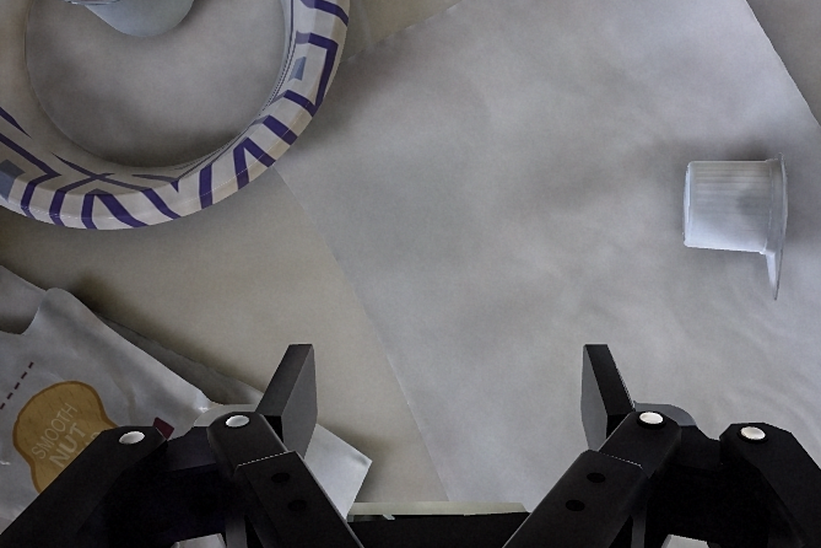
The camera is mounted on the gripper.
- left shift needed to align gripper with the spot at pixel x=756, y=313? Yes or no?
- No.
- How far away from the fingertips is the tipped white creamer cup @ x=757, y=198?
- 11.6 centimeters.
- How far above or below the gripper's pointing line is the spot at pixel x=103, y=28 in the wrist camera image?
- 7.9 centimeters up.
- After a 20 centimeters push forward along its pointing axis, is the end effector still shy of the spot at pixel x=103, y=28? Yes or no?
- No.
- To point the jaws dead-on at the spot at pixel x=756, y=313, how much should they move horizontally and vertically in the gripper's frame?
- 10.6 centimeters right, 1.5 centimeters down.
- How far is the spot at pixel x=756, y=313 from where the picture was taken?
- 28.9 centimeters.
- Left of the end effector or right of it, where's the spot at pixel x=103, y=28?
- Left.
